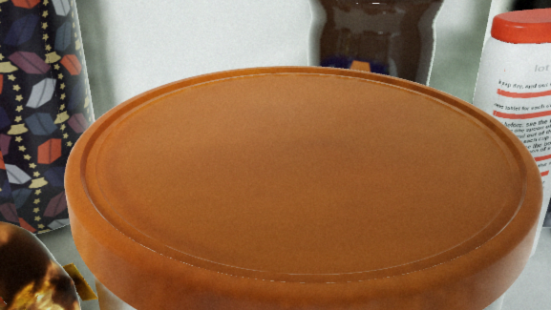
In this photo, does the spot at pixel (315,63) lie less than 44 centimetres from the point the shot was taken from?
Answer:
yes
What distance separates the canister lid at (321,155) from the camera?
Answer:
about 9.0 centimetres
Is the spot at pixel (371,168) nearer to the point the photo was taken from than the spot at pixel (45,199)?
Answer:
yes
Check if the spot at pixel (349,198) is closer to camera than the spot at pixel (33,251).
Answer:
yes
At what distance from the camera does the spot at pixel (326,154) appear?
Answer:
about 9.0 centimetres
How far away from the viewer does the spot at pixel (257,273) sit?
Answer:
about 6.4 centimetres
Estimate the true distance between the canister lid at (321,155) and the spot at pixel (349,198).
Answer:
about 1.3 centimetres
